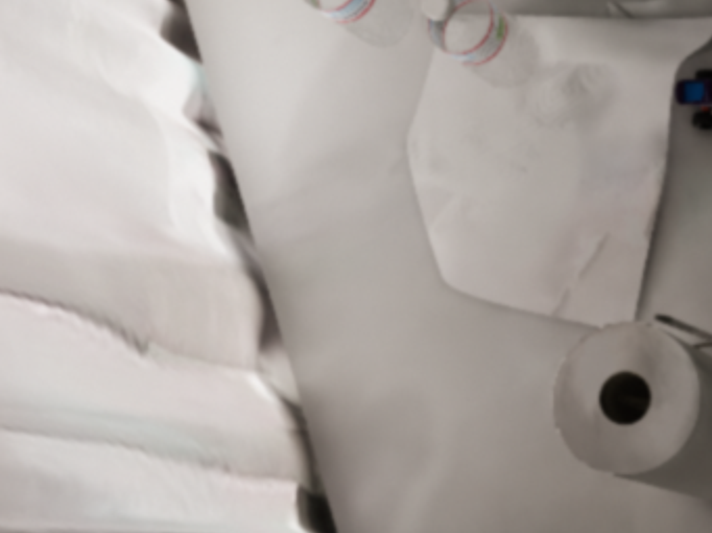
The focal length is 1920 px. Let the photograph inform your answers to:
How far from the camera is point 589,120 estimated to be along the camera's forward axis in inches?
71.87

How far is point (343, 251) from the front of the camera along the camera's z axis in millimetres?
1923

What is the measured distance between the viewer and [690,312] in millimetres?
1765

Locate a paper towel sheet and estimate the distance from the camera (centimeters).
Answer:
(508, 170), 185.3 centimeters

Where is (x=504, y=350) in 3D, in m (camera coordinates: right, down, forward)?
(0.142, 0.080, 1.834)

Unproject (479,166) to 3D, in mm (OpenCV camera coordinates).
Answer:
(120, -97, 1870)

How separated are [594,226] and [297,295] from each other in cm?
31.9

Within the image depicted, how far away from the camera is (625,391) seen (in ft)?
5.04

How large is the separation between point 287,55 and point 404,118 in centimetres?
15.4

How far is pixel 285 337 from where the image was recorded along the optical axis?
193.4 centimetres

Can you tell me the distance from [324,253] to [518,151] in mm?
226

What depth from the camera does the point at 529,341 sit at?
182.5 cm

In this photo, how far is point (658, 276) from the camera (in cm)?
178.3

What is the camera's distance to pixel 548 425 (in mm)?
1803
